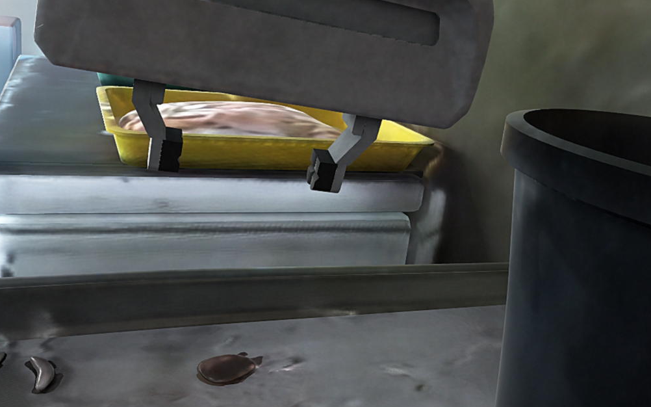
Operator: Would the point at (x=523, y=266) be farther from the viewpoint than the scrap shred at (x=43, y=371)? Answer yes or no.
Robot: No.
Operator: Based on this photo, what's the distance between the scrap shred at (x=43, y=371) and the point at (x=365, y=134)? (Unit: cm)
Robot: 29 cm.
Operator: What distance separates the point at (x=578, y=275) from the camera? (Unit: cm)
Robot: 29 cm.
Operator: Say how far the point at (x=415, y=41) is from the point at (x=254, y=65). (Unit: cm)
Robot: 8 cm.
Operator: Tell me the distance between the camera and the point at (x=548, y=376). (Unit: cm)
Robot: 32 cm.
